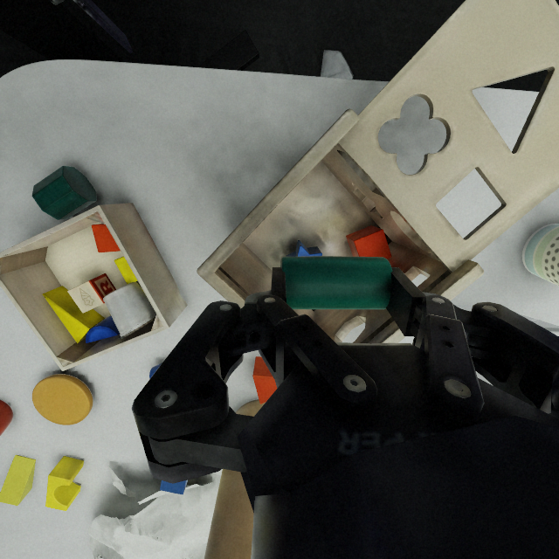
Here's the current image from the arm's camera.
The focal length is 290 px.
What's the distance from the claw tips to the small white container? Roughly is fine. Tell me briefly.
The gap is 0.22 metres.

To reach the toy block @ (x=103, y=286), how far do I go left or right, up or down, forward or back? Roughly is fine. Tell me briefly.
Go 0.23 metres to the left, 0.07 metres down and 0.14 metres forward.

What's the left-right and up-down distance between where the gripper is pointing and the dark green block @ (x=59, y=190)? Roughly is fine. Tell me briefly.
Correction is 0.24 metres to the left and 0.03 metres up.

